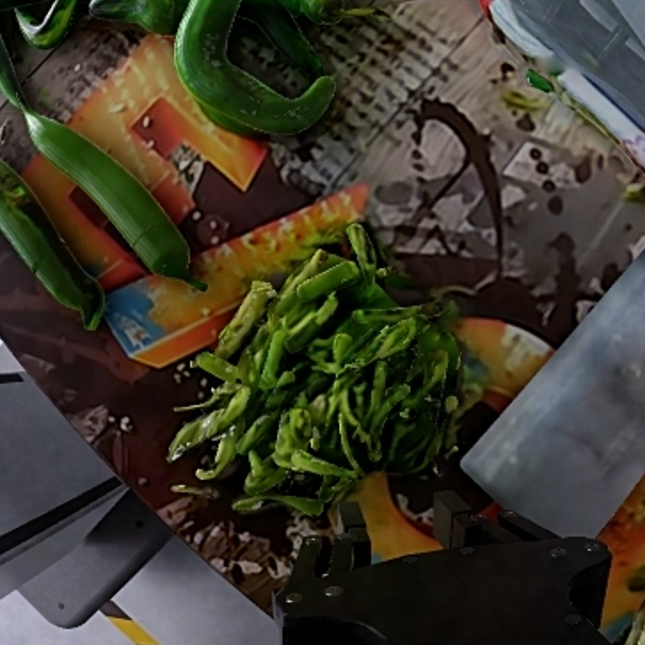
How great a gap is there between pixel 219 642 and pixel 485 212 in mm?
1059

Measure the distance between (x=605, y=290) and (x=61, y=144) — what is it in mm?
300

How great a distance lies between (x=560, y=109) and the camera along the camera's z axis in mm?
271

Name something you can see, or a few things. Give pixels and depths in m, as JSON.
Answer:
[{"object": "curled green pepper", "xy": [242, 96], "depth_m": 0.255}, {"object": "long dark green pepper", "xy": [295, 47], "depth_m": 0.264}, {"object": "slim green pepper", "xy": [63, 4], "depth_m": 0.266}, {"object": "cleaver", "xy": [560, 420], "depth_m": 0.261}]

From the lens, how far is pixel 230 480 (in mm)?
272

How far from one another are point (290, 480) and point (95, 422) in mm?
108

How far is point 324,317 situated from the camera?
25.2 cm

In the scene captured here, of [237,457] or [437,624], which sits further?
[237,457]

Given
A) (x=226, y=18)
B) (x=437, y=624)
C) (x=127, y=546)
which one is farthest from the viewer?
(x=127, y=546)

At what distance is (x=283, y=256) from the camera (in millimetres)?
274

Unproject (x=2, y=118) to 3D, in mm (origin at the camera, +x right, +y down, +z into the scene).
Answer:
(-199, -121, 283)

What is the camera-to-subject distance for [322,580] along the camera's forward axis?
0.435 ft

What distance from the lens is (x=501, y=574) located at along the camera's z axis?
12.6 cm

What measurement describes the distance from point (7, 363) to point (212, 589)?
59.5 cm

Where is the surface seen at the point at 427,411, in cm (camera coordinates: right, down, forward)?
(5.0, 4.3, 25.8)

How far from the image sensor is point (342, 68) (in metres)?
0.28

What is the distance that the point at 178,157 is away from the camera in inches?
10.93

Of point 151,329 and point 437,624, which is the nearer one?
point 437,624
